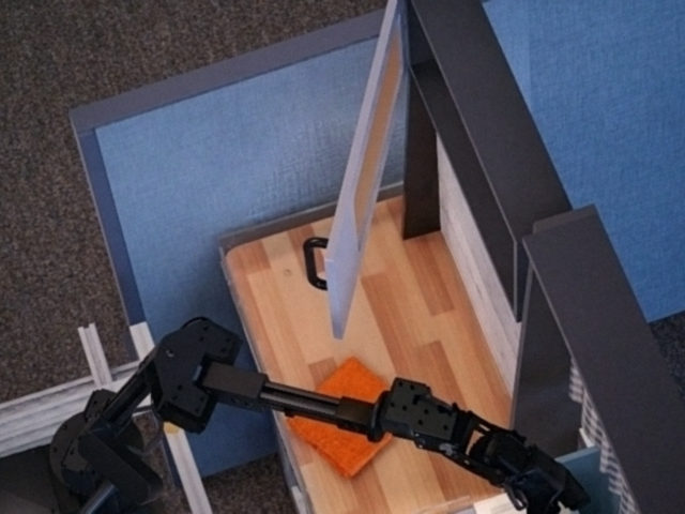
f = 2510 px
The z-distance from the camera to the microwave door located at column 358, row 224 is 2.43 m.
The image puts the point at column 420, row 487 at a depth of 2.72 m.
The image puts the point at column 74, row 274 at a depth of 3.50 m.
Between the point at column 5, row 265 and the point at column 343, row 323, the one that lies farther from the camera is the point at column 5, row 265.
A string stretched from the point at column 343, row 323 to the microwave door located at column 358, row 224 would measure 0.10 m.
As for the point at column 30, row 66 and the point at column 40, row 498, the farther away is the point at column 30, row 66.
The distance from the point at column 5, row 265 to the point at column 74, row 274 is 0.10 m.
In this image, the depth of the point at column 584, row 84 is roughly 2.92 m.
